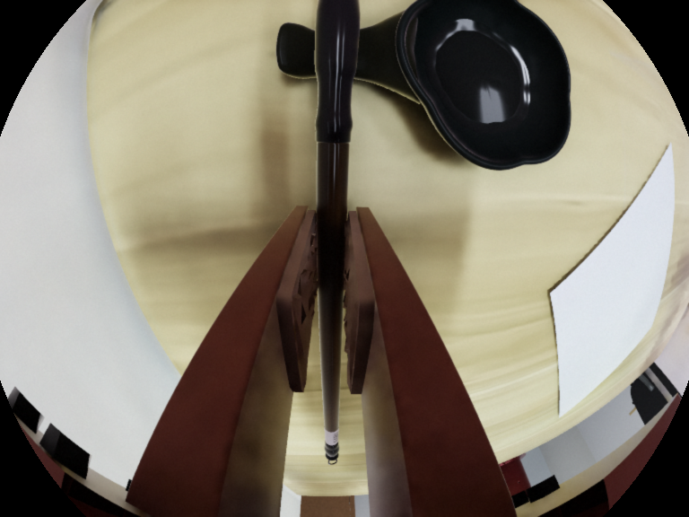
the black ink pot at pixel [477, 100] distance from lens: 2.7 inches
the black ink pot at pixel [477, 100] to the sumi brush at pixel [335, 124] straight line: 2.4 inches
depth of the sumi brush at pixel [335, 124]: 1.9 inches
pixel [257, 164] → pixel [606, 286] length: 9.1 inches
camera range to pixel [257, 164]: 3.3 inches
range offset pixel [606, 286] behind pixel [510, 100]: 1.8 inches
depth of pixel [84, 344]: 2.7 inches
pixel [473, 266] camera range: 4.1 inches
